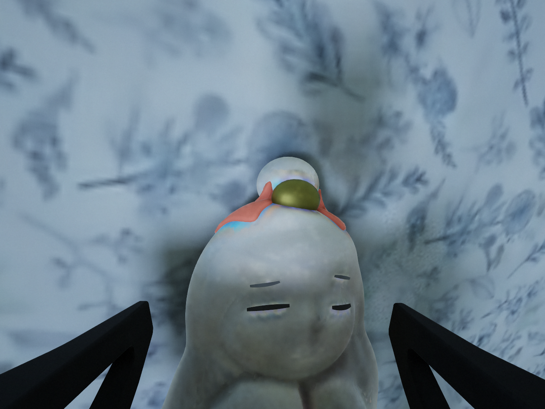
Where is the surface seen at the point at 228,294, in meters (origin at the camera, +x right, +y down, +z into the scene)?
(-0.014, 0.028, 0.096)

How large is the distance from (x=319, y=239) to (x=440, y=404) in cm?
5.8

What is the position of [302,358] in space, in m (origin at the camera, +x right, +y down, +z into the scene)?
(0.009, 0.045, 0.089)

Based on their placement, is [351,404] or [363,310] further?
[363,310]

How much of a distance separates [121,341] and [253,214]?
5.3 cm

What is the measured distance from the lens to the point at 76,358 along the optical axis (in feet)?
0.226

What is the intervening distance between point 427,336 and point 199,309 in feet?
0.226

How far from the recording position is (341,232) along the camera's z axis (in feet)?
0.345

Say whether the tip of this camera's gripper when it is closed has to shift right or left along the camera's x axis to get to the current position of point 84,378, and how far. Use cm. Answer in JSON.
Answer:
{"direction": "left", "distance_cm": 4.4}

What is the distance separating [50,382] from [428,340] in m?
0.090

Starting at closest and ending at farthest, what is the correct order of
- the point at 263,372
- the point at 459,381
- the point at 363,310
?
the point at 459,381
the point at 263,372
the point at 363,310

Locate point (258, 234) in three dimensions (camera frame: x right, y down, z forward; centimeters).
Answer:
(-0.4, 1.0, 9.6)

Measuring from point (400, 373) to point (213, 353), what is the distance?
62 millimetres

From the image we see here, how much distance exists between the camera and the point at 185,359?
0.109m

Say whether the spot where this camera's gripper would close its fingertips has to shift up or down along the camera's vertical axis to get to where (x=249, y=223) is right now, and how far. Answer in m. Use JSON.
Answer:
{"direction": "up", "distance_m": 0.034}

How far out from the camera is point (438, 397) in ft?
0.291

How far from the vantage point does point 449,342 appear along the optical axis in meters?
0.077

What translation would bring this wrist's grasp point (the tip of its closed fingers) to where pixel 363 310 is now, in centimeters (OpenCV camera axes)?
(3.5, 0.0, 0.6)

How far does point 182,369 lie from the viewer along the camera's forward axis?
107 mm

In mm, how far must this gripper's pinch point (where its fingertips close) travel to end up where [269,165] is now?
54

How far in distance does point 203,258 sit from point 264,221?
0.081ft

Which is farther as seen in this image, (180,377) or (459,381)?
(180,377)

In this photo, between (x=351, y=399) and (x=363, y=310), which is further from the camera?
(x=363, y=310)

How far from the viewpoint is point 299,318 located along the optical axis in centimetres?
8.9

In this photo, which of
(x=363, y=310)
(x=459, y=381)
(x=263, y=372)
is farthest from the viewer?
(x=363, y=310)

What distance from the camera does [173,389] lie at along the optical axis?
0.108 metres

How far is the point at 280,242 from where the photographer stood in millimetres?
94
